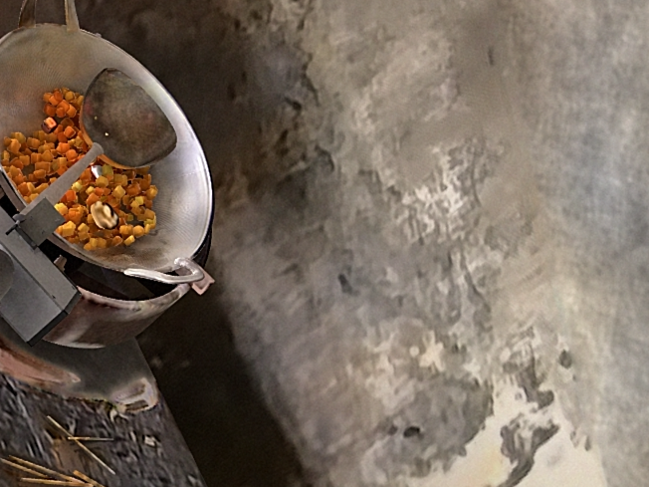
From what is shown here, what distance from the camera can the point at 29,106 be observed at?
3.004m

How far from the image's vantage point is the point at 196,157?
3.052 meters

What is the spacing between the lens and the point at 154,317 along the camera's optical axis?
2.967 m

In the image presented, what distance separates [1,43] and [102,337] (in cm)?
29.2

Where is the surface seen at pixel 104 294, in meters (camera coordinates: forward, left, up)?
(3.016, 0.213, -0.049)

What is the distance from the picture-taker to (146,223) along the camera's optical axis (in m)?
3.010

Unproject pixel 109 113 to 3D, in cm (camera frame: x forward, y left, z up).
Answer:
(301.5, 20.7, 12.6)

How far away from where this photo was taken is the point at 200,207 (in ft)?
9.921

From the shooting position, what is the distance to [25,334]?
8.615 feet

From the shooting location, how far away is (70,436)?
2.974 m

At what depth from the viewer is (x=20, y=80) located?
9.812ft

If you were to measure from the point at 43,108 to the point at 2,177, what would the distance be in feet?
0.582

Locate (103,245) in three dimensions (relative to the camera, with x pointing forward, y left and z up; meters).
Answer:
(2.950, 0.209, -0.002)

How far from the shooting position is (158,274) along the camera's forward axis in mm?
2882
